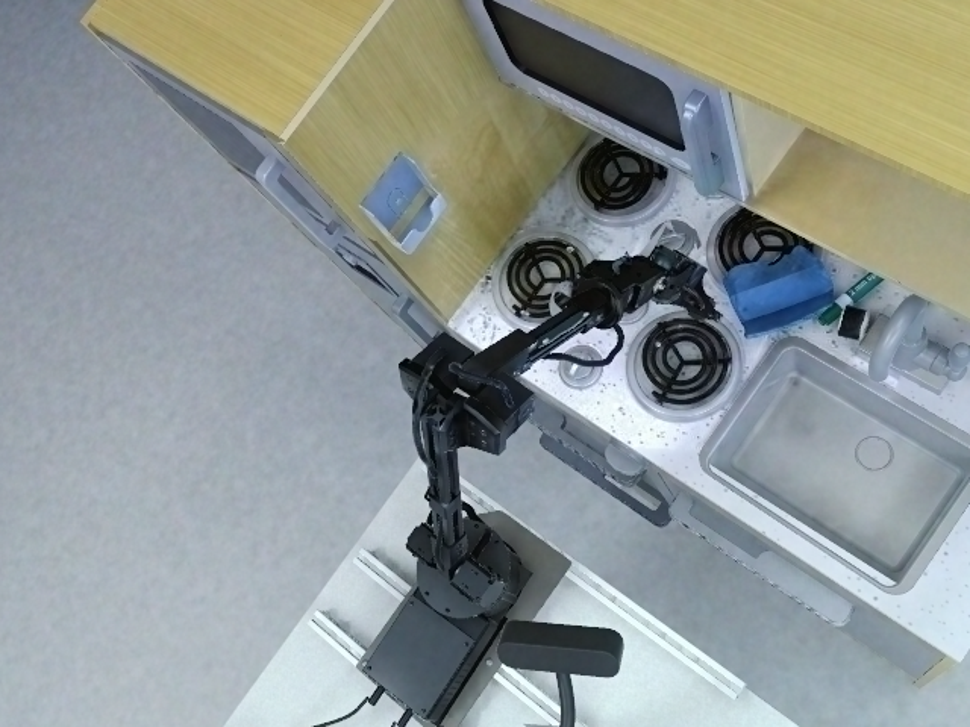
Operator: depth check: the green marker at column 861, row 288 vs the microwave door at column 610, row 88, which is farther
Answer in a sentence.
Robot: The green marker, it's more distant.
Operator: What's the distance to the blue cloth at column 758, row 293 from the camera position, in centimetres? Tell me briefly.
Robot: Somewhere near 122.9 cm.
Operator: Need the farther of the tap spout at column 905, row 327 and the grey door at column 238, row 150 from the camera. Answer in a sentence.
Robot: The grey door is the more distant one.
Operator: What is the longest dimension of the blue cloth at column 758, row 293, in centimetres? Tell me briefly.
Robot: Somewhere around 11.2 cm.
